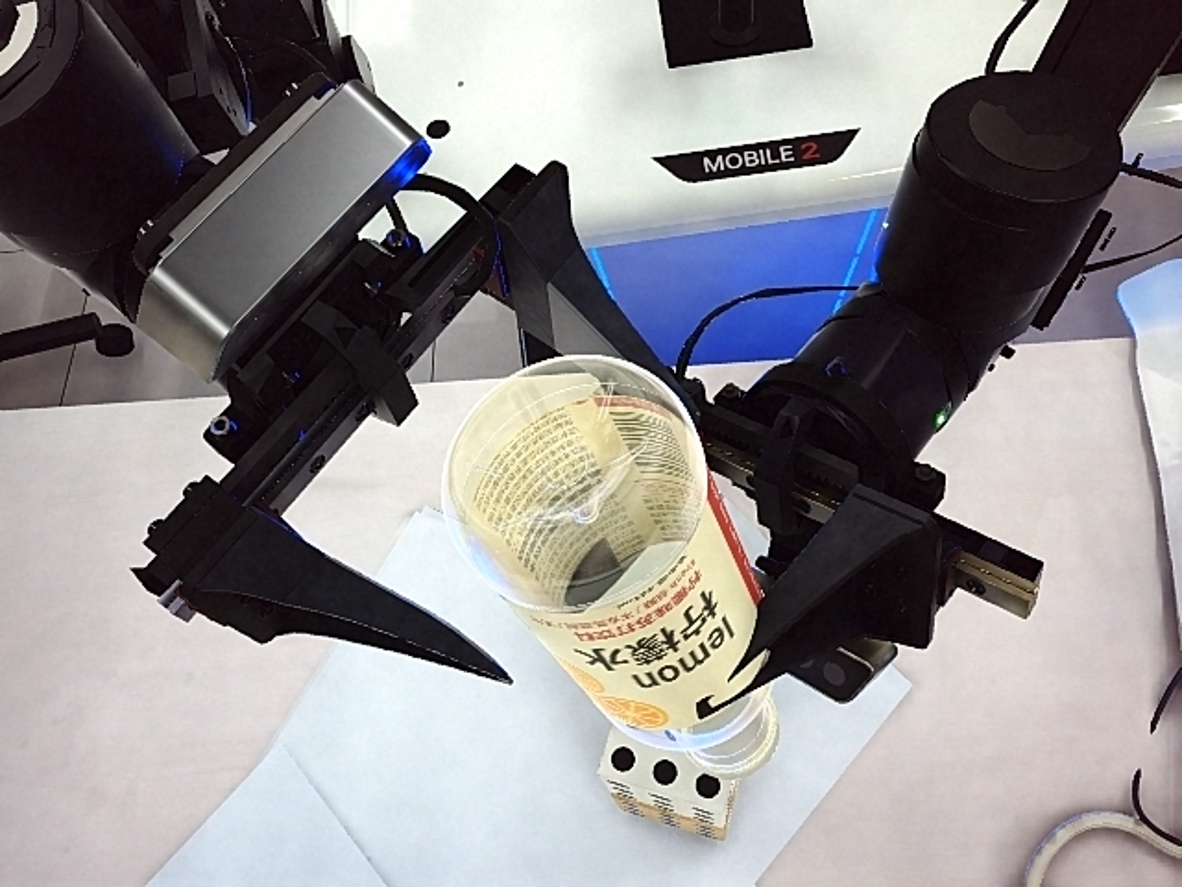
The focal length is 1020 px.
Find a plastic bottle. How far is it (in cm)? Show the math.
Position in the image: (562, 462)
Edges: (517, 613), (733, 525)
Span in pixels = √((733 − 517)² + (613 − 525)²) = 233 px
Real span ≈ 6.0 cm
Depth = focal length × real span / span in pixels = 1020 × 6.0 / 233 = 26.3 cm
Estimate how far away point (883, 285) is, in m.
0.361
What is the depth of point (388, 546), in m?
0.633
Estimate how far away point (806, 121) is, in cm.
74.0
